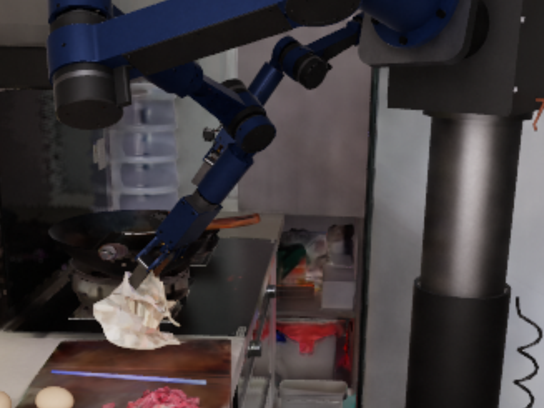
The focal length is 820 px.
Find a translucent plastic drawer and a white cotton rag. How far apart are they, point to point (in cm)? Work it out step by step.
Translucent plastic drawer: at (162, 147), depth ≈ 259.6 cm
White cotton rag: at (125, 317), depth ≈ 138.9 cm
Difference in the image plane ≈ 57.0 cm
Depth difference = 259.6 − 138.9 = 120.7 cm
Straight-line distance = √(difference in the image plane² + depth difference²) = √(57.0² + 120.7²) = 133.5 cm
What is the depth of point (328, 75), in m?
2.697
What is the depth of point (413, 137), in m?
2.662
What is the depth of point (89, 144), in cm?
218.3
